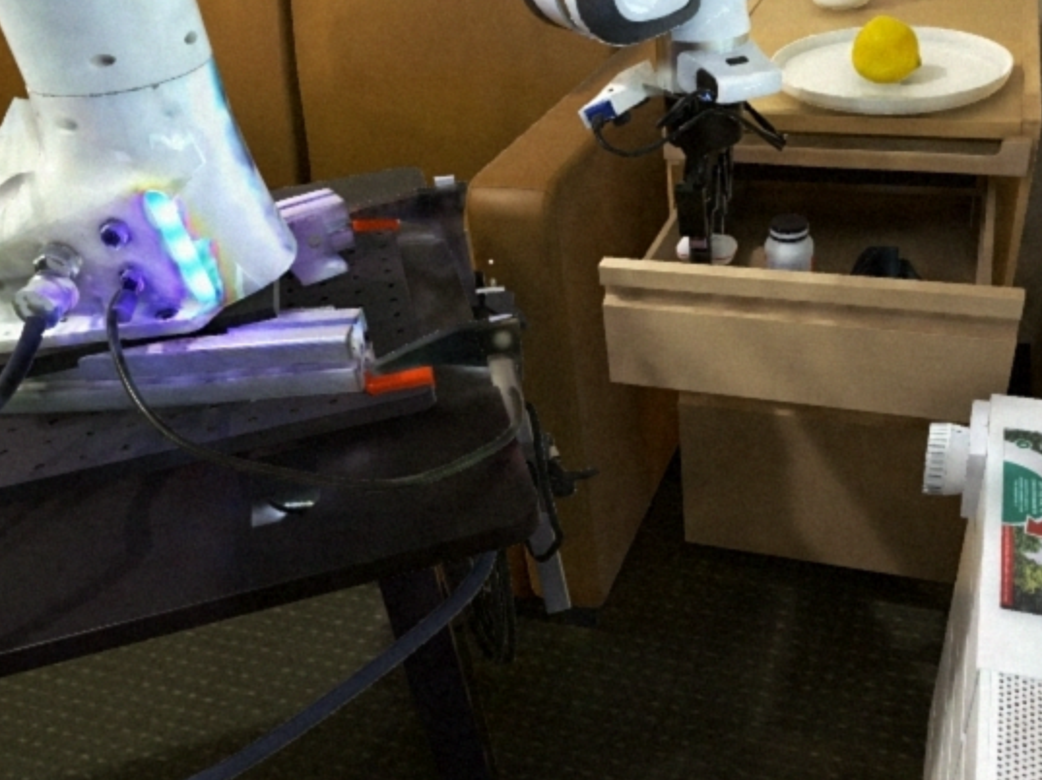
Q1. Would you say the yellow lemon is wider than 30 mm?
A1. yes

